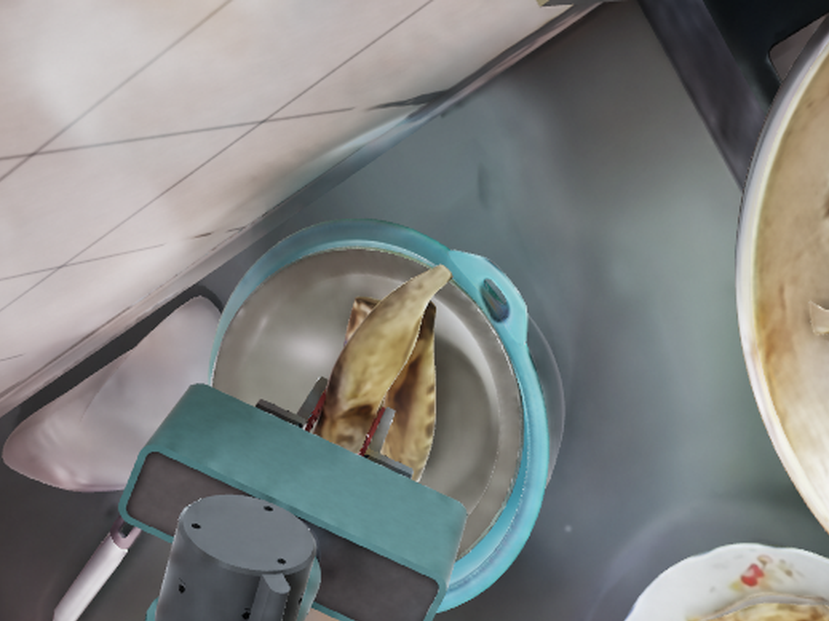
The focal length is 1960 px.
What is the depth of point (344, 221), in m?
1.053
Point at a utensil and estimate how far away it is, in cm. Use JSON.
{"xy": [107, 561], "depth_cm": 131.3}
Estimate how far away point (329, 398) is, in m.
1.024
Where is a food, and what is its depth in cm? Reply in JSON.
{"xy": [350, 388], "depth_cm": 101.9}
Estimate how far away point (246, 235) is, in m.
1.181
